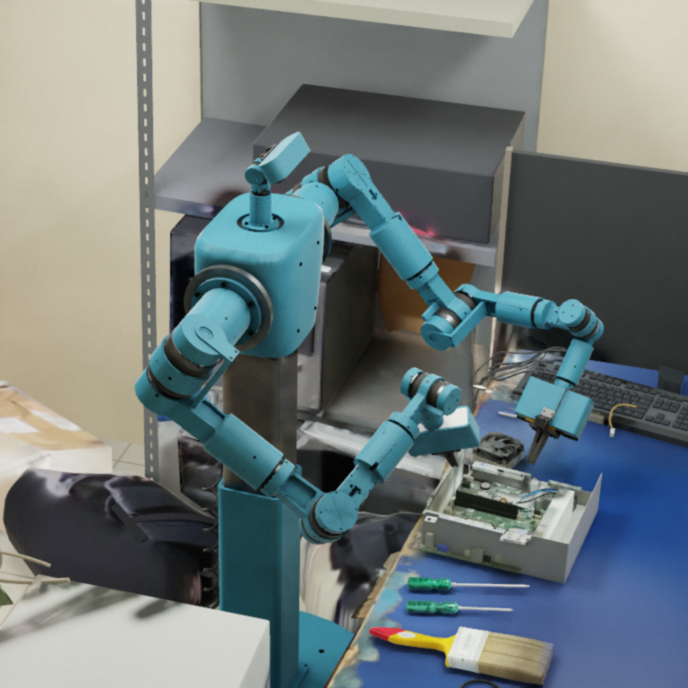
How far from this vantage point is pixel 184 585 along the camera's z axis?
14.699ft

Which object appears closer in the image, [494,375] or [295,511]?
[295,511]

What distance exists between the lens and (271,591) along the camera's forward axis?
12.350ft

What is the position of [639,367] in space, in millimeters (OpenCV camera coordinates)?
(693, 56, 4173)

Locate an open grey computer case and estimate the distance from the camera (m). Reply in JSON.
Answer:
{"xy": [487, 537], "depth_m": 3.455}

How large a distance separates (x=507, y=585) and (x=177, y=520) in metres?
1.356

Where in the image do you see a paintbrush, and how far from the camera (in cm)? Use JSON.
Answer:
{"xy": [496, 649], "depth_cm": 321.7}

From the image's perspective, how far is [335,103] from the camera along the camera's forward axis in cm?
441.5

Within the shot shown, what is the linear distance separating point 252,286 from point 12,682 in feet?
3.002

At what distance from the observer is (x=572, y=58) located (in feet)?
14.472

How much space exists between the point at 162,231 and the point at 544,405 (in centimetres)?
165.1

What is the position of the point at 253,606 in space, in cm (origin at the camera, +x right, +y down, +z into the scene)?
(-19.2, 56.0, 379.9)

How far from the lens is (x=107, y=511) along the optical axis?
4547 millimetres

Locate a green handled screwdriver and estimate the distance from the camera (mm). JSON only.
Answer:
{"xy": [417, 585], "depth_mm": 3400}

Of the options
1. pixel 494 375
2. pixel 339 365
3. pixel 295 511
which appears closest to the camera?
pixel 295 511

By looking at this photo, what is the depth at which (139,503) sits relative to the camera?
180.81 inches

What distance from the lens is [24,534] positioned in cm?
461.2

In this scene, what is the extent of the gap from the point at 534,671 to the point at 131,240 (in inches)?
88.46

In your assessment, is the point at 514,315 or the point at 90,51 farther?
the point at 90,51

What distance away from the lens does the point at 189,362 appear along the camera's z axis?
10.155ft
